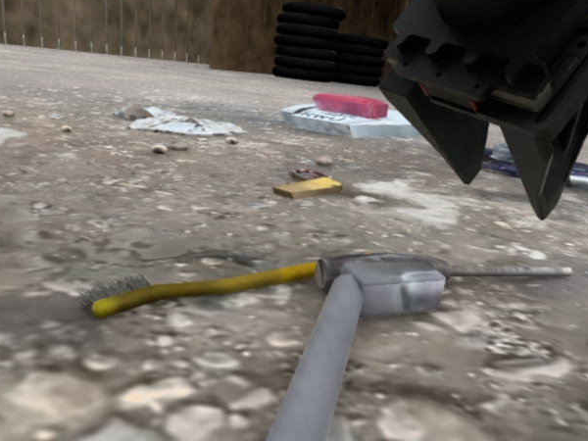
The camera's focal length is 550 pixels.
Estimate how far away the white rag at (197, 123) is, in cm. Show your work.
True size ≈ 21.6 cm
Endpoints: (144, 118), (242, 128)
Size in pixels = √((242 − 144)² + (128 − 118)²) = 99 px
Depth = focal length × true size / size in pixels = 550 × 21.6 / 99 = 120.0 cm
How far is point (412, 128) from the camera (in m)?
1.526
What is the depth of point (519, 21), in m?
0.206
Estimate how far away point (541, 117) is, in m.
0.205
